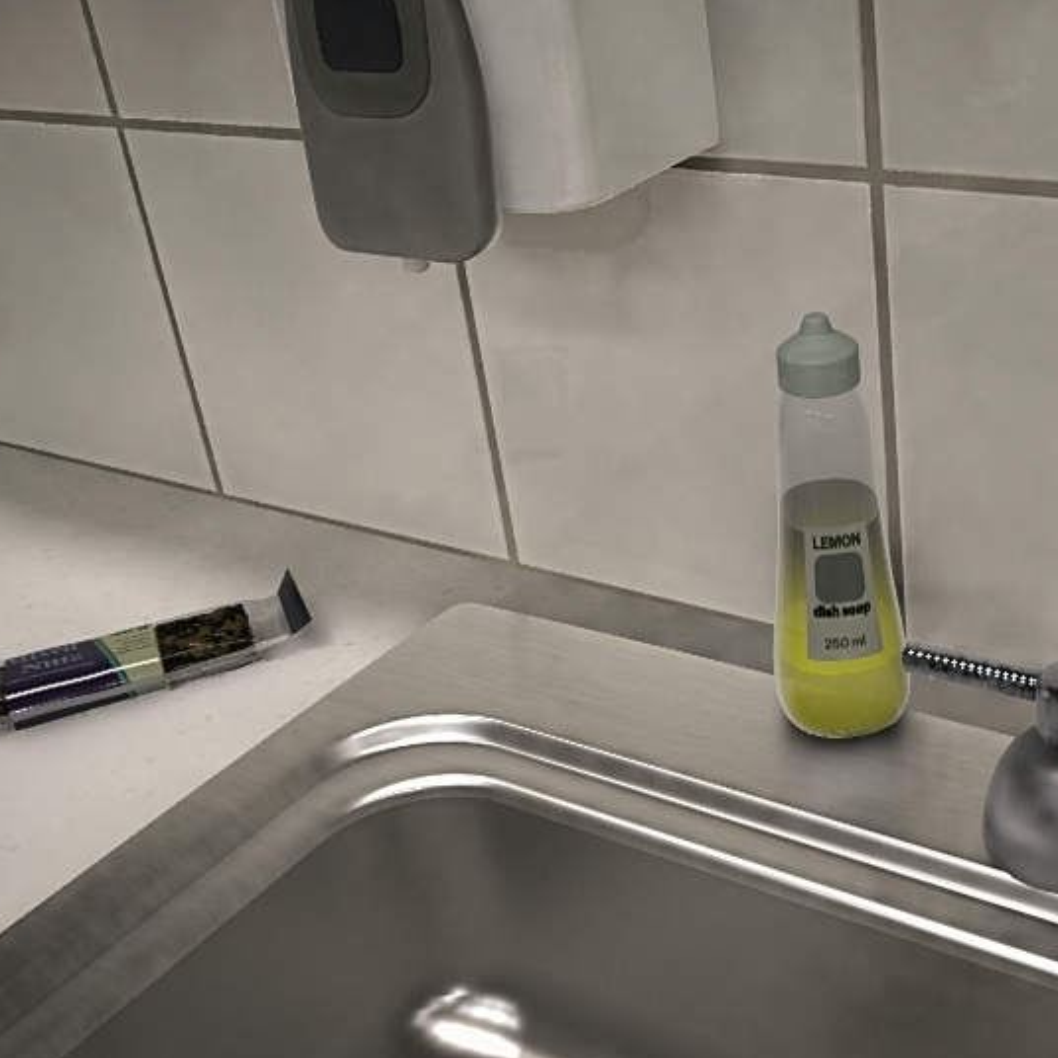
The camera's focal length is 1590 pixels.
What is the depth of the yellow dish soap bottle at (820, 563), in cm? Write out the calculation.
Real span ~ 4.1 cm
Edges: (777, 567), (889, 558)
Span in the image = sqrt((889 - 777)**2 + (567 - 558)**2) = 112 px
Depth = focal length * real span / span in the image = 1590 * 4.1 / 112 = 58.2 cm
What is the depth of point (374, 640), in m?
0.708
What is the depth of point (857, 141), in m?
0.553
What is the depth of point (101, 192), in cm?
78.9
